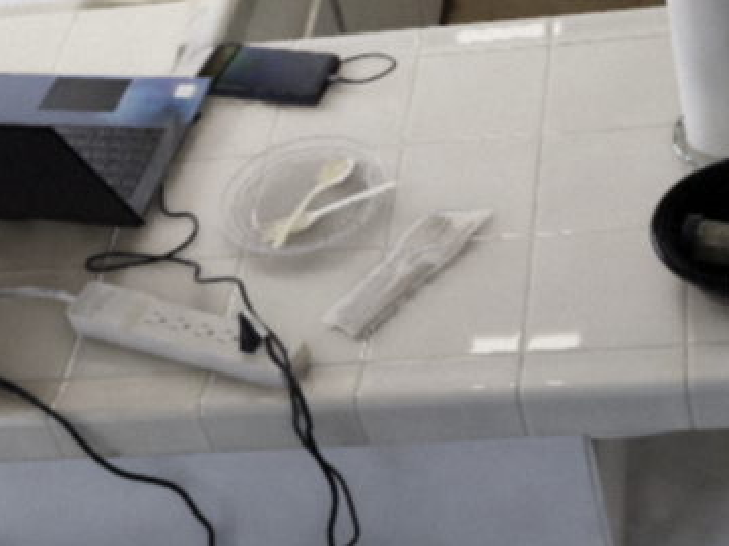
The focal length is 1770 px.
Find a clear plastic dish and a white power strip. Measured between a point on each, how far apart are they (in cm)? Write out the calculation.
Clear plastic dish: pixel (275, 193), depth ~ 189.4 cm
White power strip: pixel (133, 311), depth ~ 175.2 cm
Gap in the image plane ~ 16.4 cm
Depth gap = 189.4 - 175.2 = 14.2 cm
Total distance = sqrt(gap in the image plane**2 + depth gap**2) = sqrt(16.4**2 + 14.2**2) = 21.7 cm
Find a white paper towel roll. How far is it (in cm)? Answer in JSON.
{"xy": [715, 53], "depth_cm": 172.4}
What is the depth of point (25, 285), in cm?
185.9
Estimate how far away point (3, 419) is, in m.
1.71
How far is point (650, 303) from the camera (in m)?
1.68
